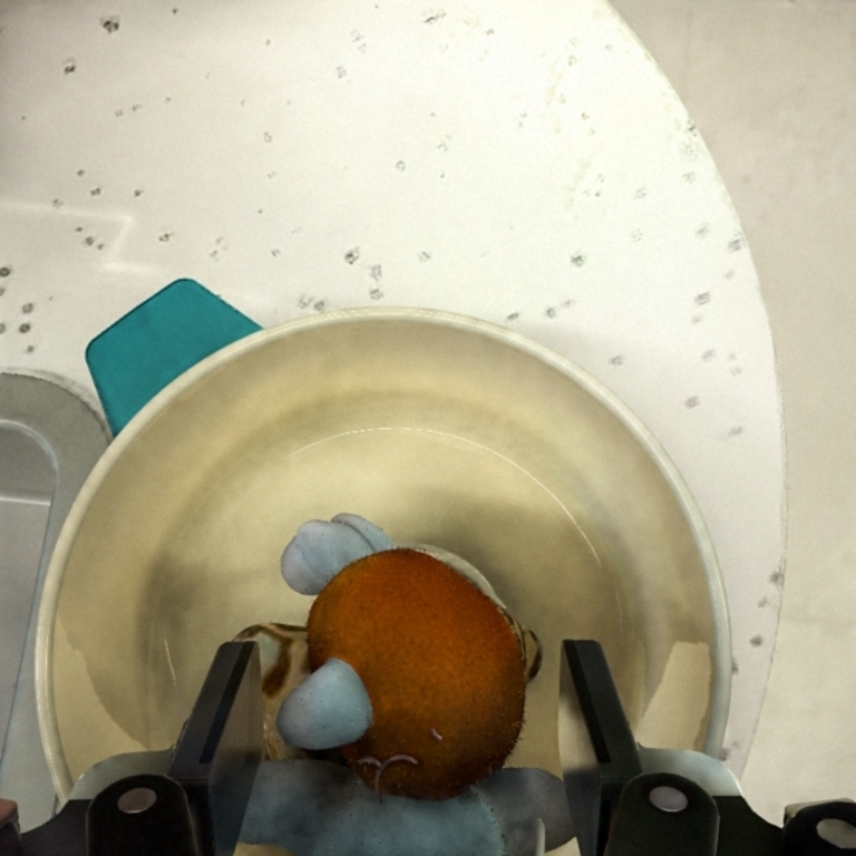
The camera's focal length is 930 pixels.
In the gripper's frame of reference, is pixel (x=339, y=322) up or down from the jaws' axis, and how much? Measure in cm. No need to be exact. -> Up by 6 cm
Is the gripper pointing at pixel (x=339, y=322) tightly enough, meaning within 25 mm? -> No
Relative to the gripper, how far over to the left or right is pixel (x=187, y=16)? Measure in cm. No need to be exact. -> Left by 7 cm
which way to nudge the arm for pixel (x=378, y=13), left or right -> Left
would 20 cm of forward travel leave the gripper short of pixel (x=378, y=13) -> No
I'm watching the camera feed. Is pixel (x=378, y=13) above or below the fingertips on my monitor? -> Above
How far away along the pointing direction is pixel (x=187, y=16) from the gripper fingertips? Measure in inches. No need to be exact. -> Around 6 in
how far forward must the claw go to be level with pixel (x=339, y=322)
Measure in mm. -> Around 34 mm
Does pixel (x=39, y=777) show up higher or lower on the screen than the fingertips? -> Lower
